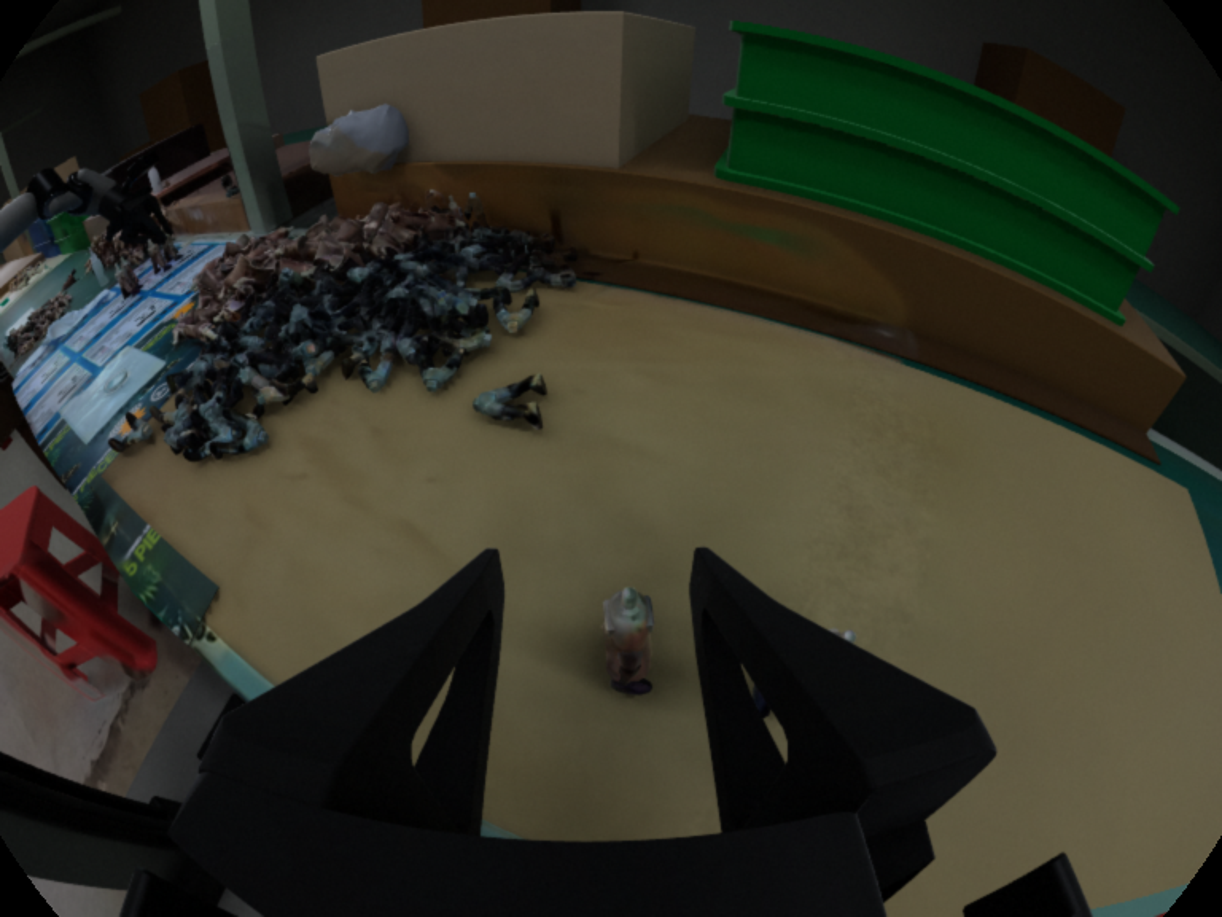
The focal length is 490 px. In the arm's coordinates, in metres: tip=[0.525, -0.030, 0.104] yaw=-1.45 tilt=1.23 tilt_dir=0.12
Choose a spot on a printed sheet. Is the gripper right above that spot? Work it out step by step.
Printed sheet: at (121, 537)
Where the gripper would land: (597, 683)
Offset right in the image ≈ -0.324 m
Offset up in the image ≈ 0.051 m
Image right, in the arm's axes = (cos(yaw), sin(yaw)) = (cos(-1.45), sin(-1.45)) = (0.121, -0.993)
Image up, in the arm's axes = (-sin(yaw), cos(yaw)) = (0.993, 0.121)
Move = offset right × image right + offset up × image up = -0.324 × (0.121, -0.993) + 0.051 × (0.993, 0.121) = (0.011, 0.328) m
New position = tip + move = (0.525, -0.030) + (0.011, 0.328) = (0.536, 0.298) m
Length of the move = √(0.011² + 0.328²) = 0.328 m
Lined up (within 0.02 m)? 0.328 ≥ 0.02, so no
